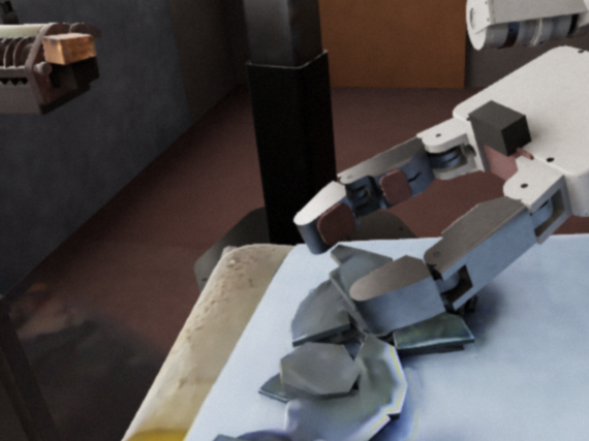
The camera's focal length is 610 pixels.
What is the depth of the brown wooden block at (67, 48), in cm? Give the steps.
True size ≈ 5.5 cm
Edges: (44, 51), (94, 46)
Size in the image = sqrt((94 - 44)^2 + (51 - 46)^2) = 50 px
Depth = focal length * true size / size in the image = 610 * 5.5 / 50 = 67.1 cm
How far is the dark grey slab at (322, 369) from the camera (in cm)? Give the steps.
True size ≈ 5.3 cm
Edges: (280, 375), (356, 366)
Size in the image = sqrt((356 - 280)^2 + (375 - 366)^2) = 77 px
Depth = focal length * true size / size in the image = 610 * 5.3 / 77 = 42.0 cm
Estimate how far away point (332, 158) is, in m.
1.459
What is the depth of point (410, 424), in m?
0.375
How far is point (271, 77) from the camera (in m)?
1.296
